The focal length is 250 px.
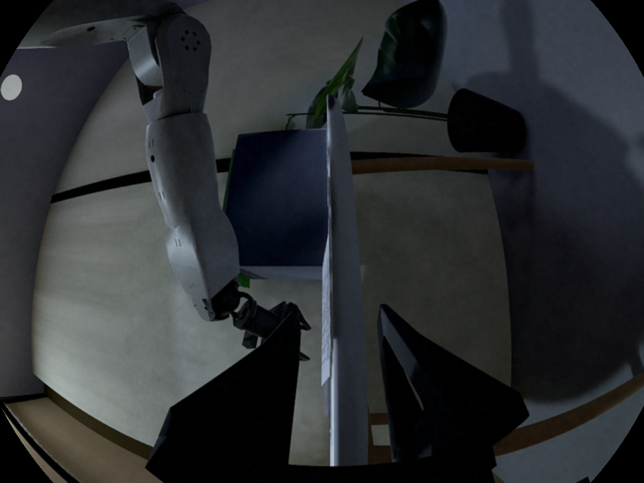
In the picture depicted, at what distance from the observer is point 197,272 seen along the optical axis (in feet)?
1.11

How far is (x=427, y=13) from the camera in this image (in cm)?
35.3

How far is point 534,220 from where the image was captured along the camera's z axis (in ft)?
2.14

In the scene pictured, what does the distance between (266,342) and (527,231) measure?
985 mm

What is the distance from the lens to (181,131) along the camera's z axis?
265mm

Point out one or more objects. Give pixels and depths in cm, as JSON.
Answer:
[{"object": "potted plant", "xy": [416, 57], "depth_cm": 48.4}, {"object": "printed sheet", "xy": [326, 370], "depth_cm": 27.3}]

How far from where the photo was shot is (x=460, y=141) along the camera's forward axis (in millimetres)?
782

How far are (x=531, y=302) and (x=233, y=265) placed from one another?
95.3 cm

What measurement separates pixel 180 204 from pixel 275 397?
0.30 metres

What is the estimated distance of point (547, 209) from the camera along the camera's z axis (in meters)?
0.58

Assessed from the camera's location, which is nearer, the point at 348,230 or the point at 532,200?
the point at 348,230

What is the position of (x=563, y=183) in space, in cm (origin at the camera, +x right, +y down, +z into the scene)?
(74.3, -17.9, 49.3)

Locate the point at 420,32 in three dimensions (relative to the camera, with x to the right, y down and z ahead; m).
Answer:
(0.236, -0.501, 0.415)

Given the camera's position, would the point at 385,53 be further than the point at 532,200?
No

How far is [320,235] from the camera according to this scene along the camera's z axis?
55.8 centimetres

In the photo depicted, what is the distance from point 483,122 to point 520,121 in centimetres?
20.3

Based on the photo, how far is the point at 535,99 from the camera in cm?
53.4

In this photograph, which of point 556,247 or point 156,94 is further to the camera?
point 556,247
